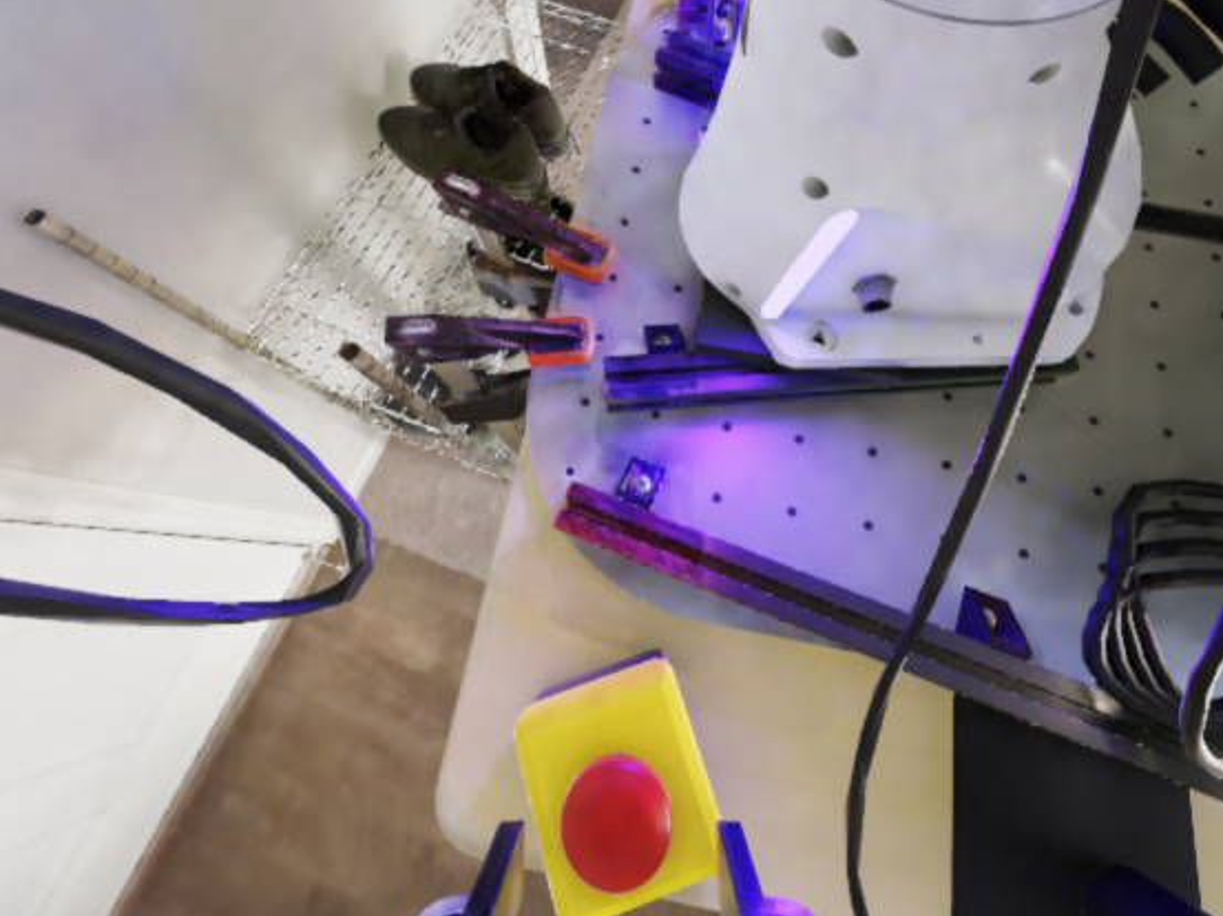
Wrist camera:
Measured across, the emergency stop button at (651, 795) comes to 6.7 cm.
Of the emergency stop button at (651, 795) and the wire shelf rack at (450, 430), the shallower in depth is the emergency stop button.
